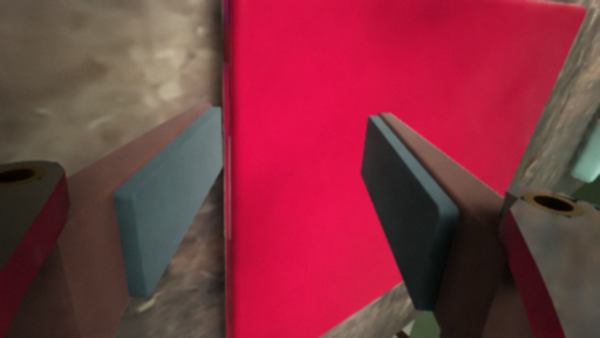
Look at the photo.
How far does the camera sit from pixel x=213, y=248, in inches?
7.5 inches
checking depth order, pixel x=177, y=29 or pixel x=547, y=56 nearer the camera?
pixel x=177, y=29
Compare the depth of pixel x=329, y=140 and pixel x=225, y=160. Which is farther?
pixel x=329, y=140
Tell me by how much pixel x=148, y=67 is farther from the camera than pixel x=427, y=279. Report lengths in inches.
2.9 inches
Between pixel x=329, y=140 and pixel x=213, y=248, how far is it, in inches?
3.4 inches
